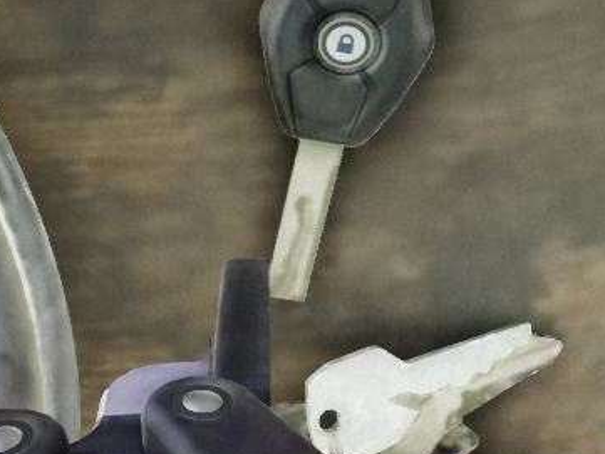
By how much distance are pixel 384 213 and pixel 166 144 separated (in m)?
0.049

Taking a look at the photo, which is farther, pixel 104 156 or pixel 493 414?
pixel 493 414

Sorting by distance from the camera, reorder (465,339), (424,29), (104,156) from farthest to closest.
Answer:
(465,339) → (104,156) → (424,29)

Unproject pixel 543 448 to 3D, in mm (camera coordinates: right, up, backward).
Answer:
(59, -54, -276)

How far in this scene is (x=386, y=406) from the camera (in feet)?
0.808

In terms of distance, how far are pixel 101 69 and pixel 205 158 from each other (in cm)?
2.8

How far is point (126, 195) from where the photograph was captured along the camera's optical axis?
0.240 m

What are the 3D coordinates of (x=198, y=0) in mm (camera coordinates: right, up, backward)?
(-20, 44, -219)

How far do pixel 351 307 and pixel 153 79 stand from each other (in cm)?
6.9

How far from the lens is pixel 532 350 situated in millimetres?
256

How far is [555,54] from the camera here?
22.5cm

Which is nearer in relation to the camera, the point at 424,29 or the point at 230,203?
the point at 424,29

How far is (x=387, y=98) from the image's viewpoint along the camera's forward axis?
217 mm

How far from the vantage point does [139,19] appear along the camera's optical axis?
8.71 inches

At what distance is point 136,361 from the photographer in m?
0.262

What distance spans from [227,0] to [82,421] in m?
0.110

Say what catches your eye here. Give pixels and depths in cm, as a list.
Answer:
- black car key [366,0]: 20.6 cm

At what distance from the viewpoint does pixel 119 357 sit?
0.857 ft
